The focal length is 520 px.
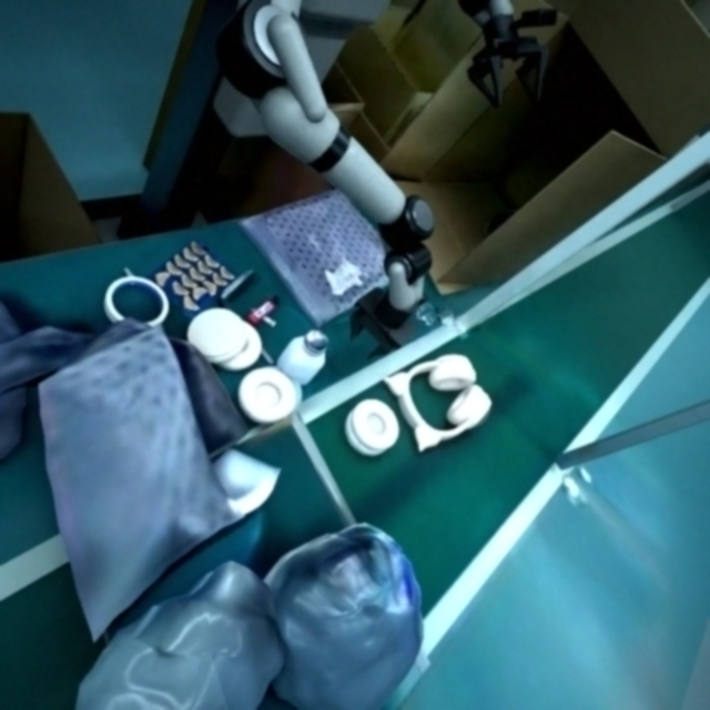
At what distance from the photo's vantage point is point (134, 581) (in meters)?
0.559

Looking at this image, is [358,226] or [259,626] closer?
[259,626]

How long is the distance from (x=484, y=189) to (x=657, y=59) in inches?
27.31

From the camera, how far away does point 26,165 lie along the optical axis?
107.3 centimetres

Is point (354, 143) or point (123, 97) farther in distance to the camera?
point (123, 97)

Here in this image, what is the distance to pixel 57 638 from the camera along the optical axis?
597mm

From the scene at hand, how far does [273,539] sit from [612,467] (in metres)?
0.994

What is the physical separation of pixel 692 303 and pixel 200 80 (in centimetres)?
208.4

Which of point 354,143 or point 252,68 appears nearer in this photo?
point 252,68

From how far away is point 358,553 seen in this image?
0.614m

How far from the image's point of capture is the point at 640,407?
5.070 feet

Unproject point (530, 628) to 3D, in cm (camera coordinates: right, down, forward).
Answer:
(32.6, 50.7, 96.0)

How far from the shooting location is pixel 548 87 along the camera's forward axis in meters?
1.280

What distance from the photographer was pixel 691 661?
1159 millimetres

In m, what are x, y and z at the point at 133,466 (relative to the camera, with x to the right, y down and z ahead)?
(-0.263, 0.132, 0.615)

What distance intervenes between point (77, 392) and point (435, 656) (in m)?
0.672

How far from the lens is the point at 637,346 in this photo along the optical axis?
1.728 m
